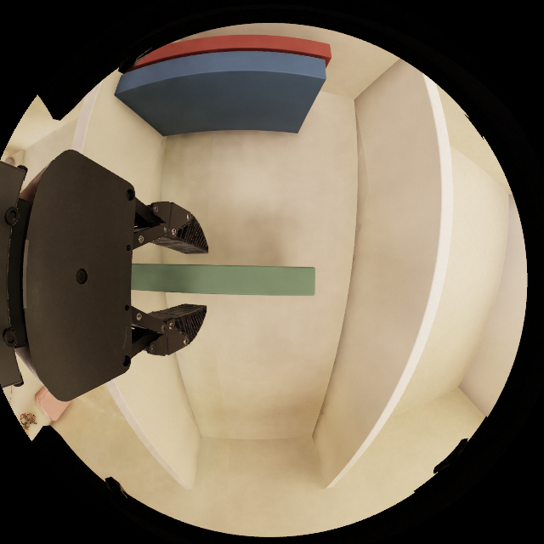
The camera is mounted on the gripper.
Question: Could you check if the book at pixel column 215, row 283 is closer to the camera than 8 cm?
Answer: No

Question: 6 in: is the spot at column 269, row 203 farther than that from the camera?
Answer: Yes

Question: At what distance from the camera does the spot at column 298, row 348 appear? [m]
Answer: 0.396 m

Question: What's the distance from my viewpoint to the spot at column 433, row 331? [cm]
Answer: 43.1 cm

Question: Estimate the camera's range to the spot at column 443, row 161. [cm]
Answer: 13.2 cm

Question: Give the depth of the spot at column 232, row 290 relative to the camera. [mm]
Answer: 172 mm

